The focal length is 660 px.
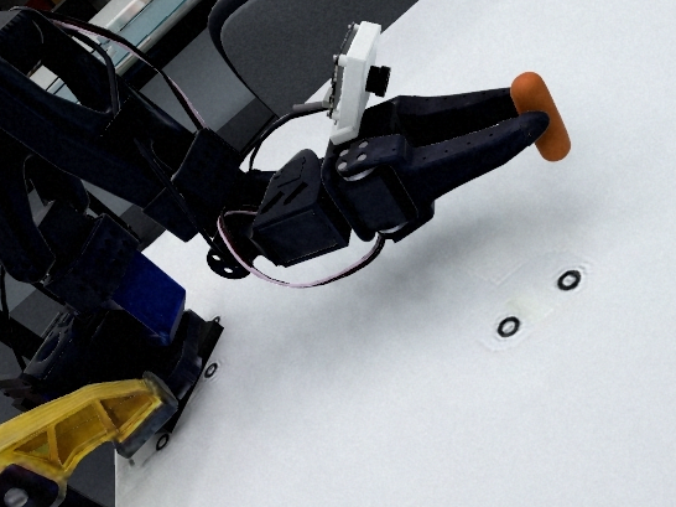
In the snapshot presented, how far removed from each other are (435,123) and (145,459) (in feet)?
0.868

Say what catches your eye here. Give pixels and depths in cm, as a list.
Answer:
- white power strip (144, 1): 190.1 cm

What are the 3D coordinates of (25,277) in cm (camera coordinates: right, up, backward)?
(-17.4, -1.3, -37.1)

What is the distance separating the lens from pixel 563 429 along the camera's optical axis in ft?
0.806

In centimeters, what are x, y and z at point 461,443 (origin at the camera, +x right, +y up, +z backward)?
(5.0, -7.7, -27.0)

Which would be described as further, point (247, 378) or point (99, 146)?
point (247, 378)

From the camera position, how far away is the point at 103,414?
37.5 cm

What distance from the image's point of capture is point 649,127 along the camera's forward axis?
322mm

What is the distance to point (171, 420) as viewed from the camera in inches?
16.10

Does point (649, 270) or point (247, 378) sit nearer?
point (649, 270)

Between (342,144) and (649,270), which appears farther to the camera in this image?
(342,144)

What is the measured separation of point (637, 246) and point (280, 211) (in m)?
0.159

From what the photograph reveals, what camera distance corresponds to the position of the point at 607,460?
0.748 feet

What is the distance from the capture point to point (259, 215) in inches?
12.78

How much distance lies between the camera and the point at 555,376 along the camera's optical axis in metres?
0.263

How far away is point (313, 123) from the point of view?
0.588m

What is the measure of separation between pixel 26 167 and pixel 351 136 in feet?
0.633

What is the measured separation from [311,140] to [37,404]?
29.6 centimetres
